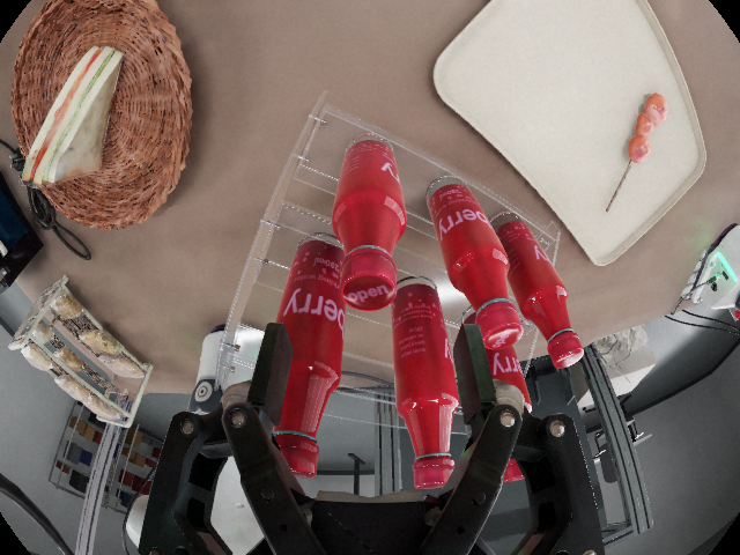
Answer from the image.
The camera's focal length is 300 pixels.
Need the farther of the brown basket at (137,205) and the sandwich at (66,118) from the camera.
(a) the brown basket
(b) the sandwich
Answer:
a
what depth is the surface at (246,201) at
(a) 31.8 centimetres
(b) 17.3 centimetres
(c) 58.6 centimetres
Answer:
a
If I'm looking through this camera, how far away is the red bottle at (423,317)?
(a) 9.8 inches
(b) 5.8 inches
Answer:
a
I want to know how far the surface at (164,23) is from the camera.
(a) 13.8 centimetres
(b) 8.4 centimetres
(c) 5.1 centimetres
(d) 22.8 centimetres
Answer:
a
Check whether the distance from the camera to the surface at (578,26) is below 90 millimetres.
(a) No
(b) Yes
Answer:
a
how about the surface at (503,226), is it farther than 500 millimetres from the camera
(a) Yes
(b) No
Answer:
b
